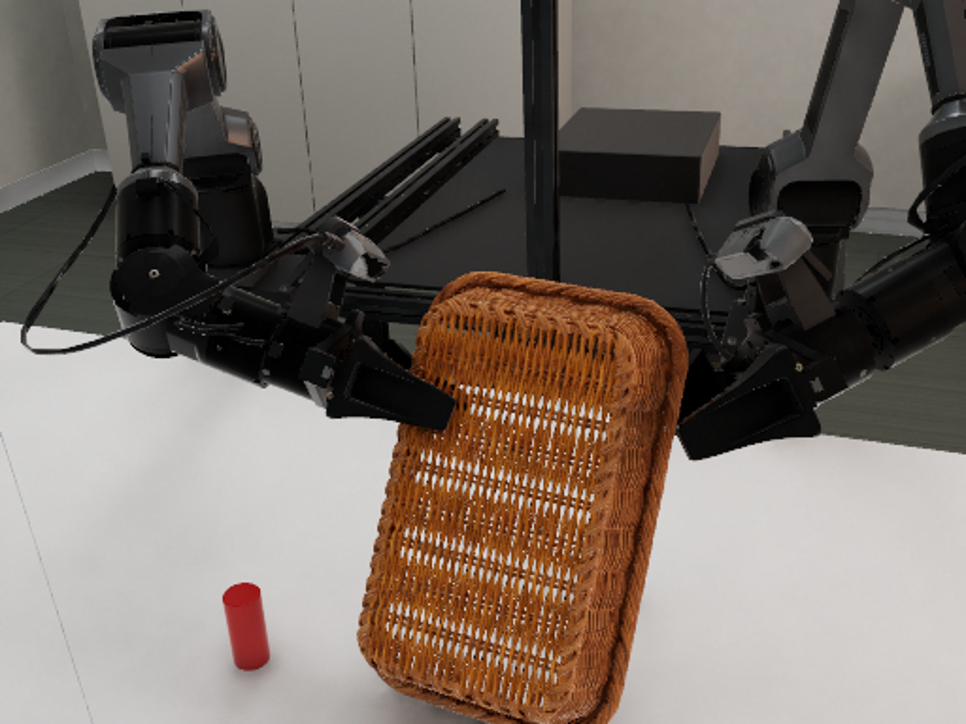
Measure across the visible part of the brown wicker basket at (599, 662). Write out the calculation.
Physical size ≈ 17.4 cm
Edges: (388, 473), (656, 528)
Size in the image = sqrt((656 - 388)^2 + (528 - 473)^2) = 274 px
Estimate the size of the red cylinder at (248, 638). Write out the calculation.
Physical size ≈ 6.6 cm
Edges: (239, 582), (254, 670)
Size in the image = sqrt((254 - 239)^2 + (670 - 582)^2) = 89 px
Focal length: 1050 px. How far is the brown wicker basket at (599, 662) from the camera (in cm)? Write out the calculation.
Depth = focal length * physical size / size in the image = 1050 * 17.4 / 274 = 66.7 cm
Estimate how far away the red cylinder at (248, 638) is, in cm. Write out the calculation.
Depth = focal length * physical size / size in the image = 1050 * 6.6 / 89 = 77.9 cm
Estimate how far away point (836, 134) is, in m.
0.905
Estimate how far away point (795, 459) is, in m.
0.989
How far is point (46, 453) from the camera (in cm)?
103.9
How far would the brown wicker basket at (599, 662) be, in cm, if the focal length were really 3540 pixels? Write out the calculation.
Depth = focal length * physical size / size in the image = 3540 * 17.4 / 274 = 224.8 cm
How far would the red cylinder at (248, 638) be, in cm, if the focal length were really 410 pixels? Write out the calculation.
Depth = focal length * physical size / size in the image = 410 * 6.6 / 89 = 30.4 cm
